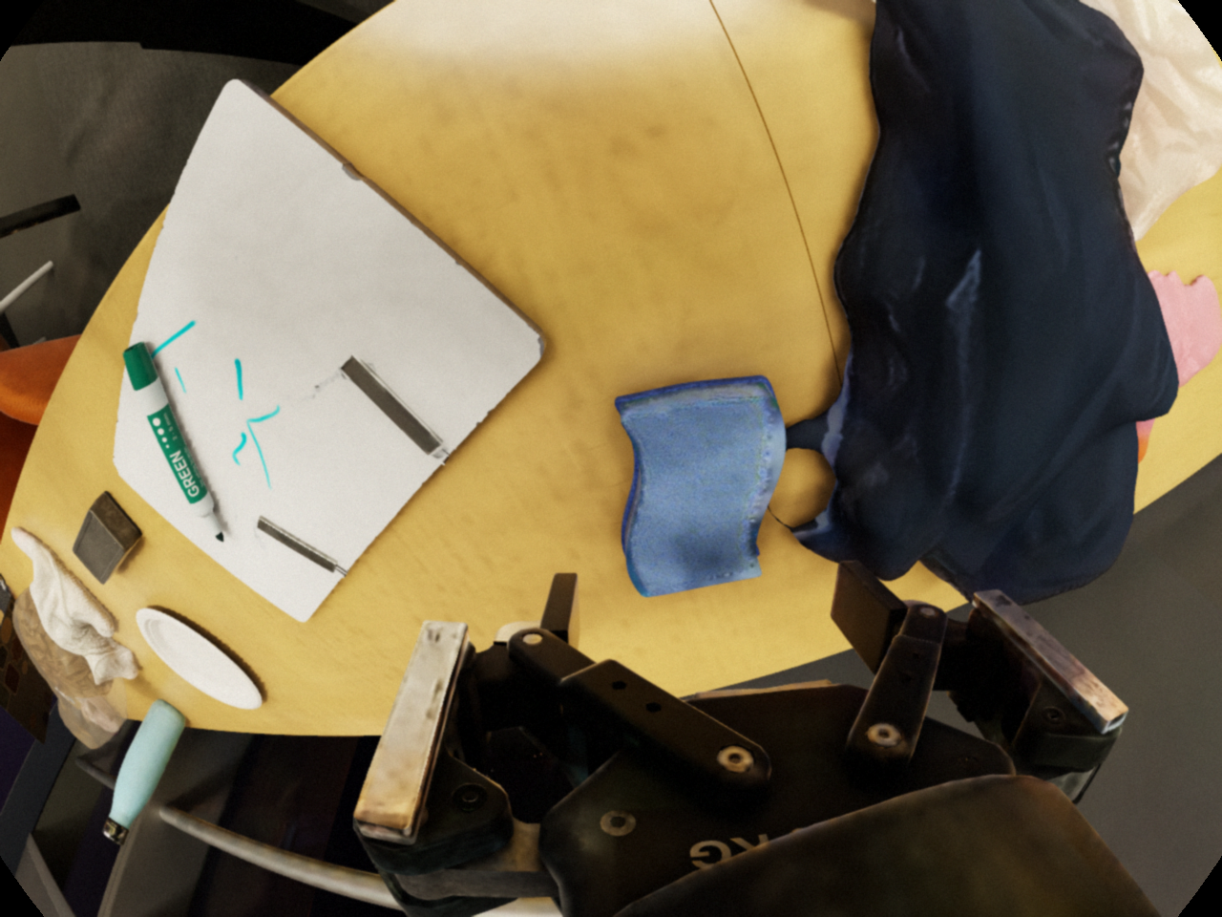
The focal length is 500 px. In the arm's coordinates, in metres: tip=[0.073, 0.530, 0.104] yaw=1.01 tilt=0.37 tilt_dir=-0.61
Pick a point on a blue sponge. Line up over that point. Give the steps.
Blue sponge: at (721, 502)
Spot straight below the gripper: (687, 478)
Error right in the picture: about 0.016 m
Error up in the picture: about -0.015 m
Picture right, in the arm's axes = (cos(yaw), sin(yaw)) = (cos(1.01), sin(1.01)) = (0.532, 0.847)
Picture up, in the arm's axes = (-sin(yaw), cos(yaw)) = (-0.847, 0.532)
Move = error right * picture right + error up * picture up = 0.016 * (0.532, 0.847) + (-0.015) * (-0.847, 0.532) = (0.021, 0.006) m
New position = tip + move = (0.073, 0.530) + (0.021, 0.006) = (0.094, 0.536) m
Length of the move = sqrt(0.021^2 + 0.006^2) = 0.022 m
Lined up before moving (within 0.02 m)? 0.022 >= 0.02, so no
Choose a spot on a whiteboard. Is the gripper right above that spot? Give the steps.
Whiteboard: at (297, 415)
Spot straight below the gripper: (687, 478)
Error right in the picture: about -0.194 m
Error up in the picture: about 0.025 m
Picture right, in the arm's axes = (cos(yaw), sin(yaw)) = (cos(1.01), sin(1.01)) = (0.532, 0.847)
Picture up, in the arm's axes = (-sin(yaw), cos(yaw)) = (-0.847, 0.532)
Move = error right * picture right + error up * picture up = -0.194 * (0.532, 0.847) + 0.025 * (-0.847, 0.532) = (-0.124, -0.151) m
New position = tip + move = (0.073, 0.530) + (-0.124, -0.151) = (-0.051, 0.379) m
Length of the move = sqrt((-0.124)^2 + (-0.151)^2) = 0.195 m
Lined up (within 0.02 m)? 0.195 >= 0.02, so no
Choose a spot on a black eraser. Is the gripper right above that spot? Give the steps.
Black eraser: at (115, 538)
Spot straight below the gripper: (687, 478)
Error right in the picture: about -0.436 m
Error up in the picture: about -0.069 m
Picture right, in the arm's axes = (cos(yaw), sin(yaw)) = (cos(1.01), sin(1.01)) = (0.532, 0.847)
Picture up, in the arm's axes = (-sin(yaw), cos(yaw)) = (-0.847, 0.532)
Move = error right * picture right + error up * picture up = -0.436 * (0.532, 0.847) + (-0.069) * (-0.847, 0.532) = (-0.174, -0.406) m
New position = tip + move = (0.073, 0.530) + (-0.174, -0.406) = (-0.101, 0.124) m
Length of the move = sqrt((-0.174)^2 + (-0.406)^2) = 0.442 m
Lined up (within 0.02 m)? 0.442 >= 0.02, so no
